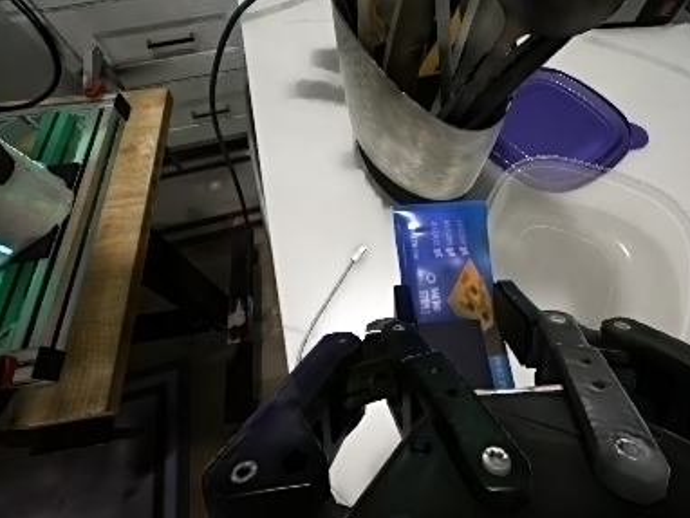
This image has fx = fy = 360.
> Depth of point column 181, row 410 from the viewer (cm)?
120.7
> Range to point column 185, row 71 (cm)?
123.6
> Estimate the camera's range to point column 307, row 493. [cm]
7.2
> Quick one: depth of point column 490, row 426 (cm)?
7.2
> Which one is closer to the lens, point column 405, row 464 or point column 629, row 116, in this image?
point column 405, row 464
